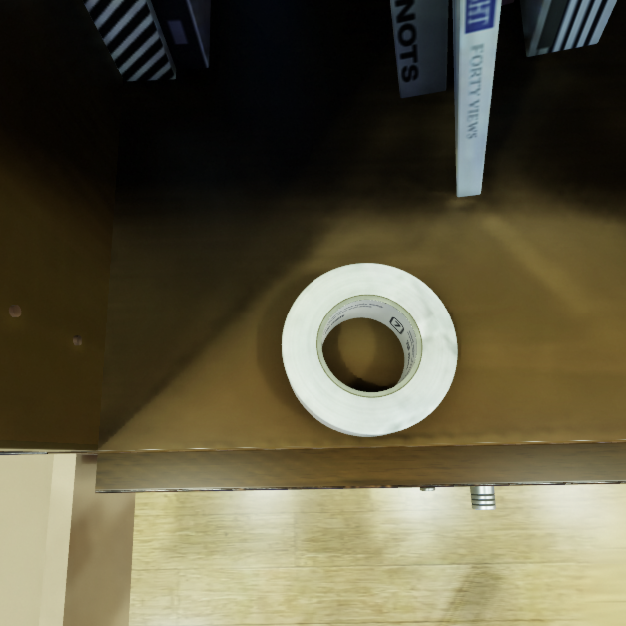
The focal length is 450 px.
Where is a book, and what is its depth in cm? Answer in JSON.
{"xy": [422, 30], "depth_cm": 16.2}
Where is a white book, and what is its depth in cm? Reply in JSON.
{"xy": [479, 23], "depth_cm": 11.0}
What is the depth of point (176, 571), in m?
1.18
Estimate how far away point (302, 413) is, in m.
0.17
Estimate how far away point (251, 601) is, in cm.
116.3
